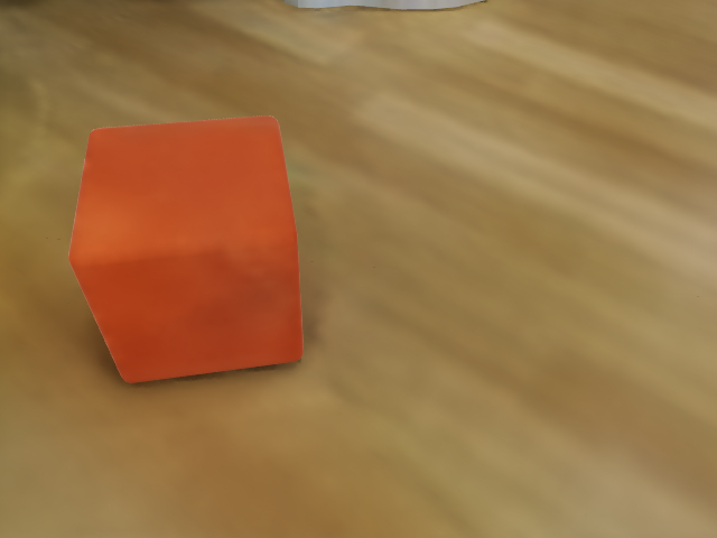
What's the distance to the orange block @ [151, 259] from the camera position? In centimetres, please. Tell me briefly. Approximately 13.9 centimeters.
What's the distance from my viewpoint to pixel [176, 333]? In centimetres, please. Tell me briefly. It's 16.0 centimeters away.
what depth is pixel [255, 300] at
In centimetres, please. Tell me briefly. Depth: 15.6 centimeters.
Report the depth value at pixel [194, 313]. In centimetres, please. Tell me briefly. Roughly 15.5 centimeters from the viewpoint.
